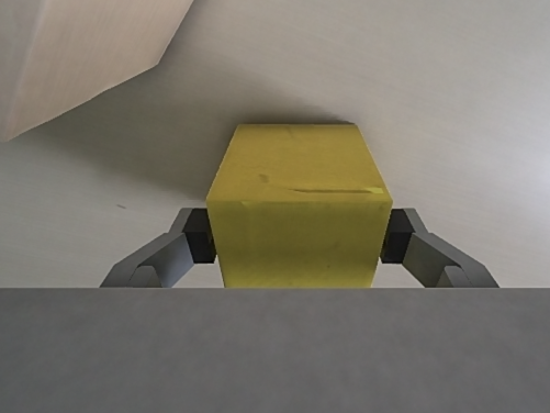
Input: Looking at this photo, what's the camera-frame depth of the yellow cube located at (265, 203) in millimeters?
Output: Estimated at 89 mm.
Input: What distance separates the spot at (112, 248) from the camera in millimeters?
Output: Maybe 201 mm.
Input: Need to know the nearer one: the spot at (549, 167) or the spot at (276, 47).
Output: The spot at (276, 47) is nearer the lens.
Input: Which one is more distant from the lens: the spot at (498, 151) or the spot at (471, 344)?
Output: The farther one is the spot at (498, 151).
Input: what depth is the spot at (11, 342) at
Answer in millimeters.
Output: Somewhere near 70 mm.
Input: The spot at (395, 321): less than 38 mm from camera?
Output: Nope
